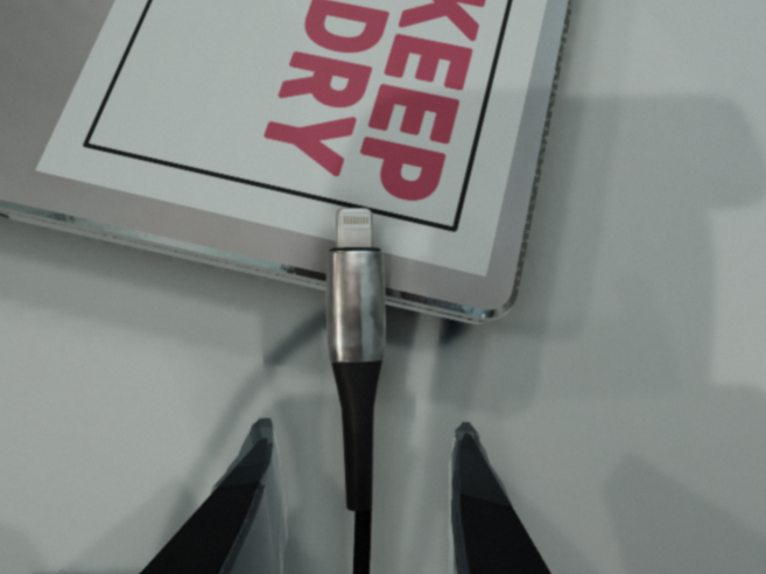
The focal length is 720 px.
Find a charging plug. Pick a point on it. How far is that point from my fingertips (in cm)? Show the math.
Where the fingertips would meet: at (363, 465), depth: about 10.6 cm
Charging plug: at (357, 309), depth: about 12.4 cm
Ahead = object depth - fingertip depth = 12.4 - 10.6 = 1.8 cm
Right of the fingertips: about -0.2 cm
Down from the fingertips: about -2.0 cm
Total distance = sqrt(ahead^2 + right^2 + down^2) = sqrt(1.8^2 + (-0.2)^2 + (-2.0)^2) = 2.7 cm
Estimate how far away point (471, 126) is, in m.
0.142
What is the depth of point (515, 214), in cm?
13.6
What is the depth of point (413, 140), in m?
0.141
